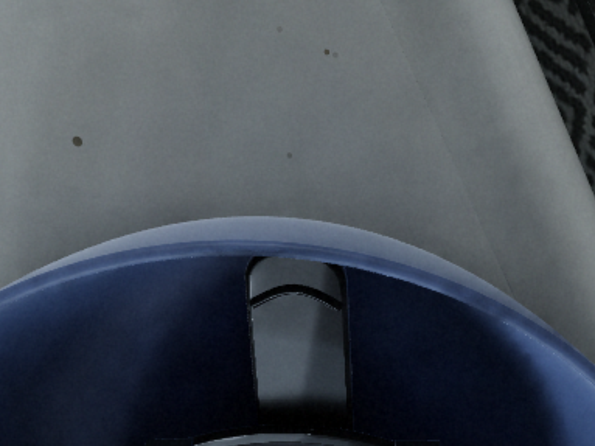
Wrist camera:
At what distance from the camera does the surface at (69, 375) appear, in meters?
around 0.213m

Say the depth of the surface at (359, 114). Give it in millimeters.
around 196mm

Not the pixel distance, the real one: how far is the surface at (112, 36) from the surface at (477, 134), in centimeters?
around 8.2cm

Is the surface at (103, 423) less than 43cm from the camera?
yes

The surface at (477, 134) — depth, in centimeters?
around 19.6cm

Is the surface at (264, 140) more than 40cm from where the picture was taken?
no

